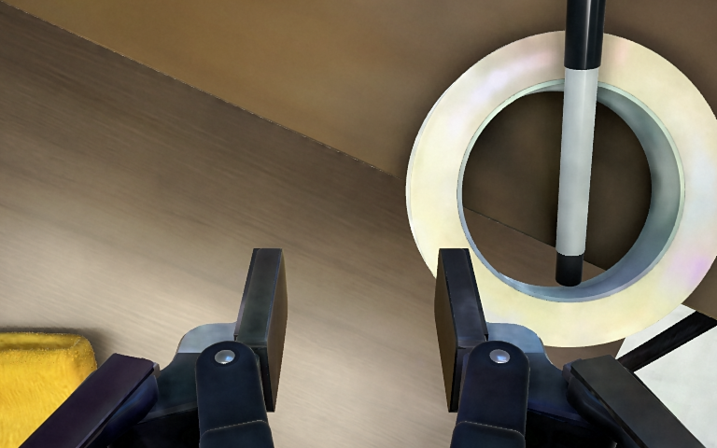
- forward gap from the fingertips along the gripper's axis to the point at (390,248) (millimeters): 186
- the point at (390,248) lateral position vs fingertips (millimeters; positive means right): 18
- the point at (313,109) lateral offset from jaws (millimeters; count right as positive): -18
- the point at (507,203) along-axis offset from the jaw tips (millimeters): 86
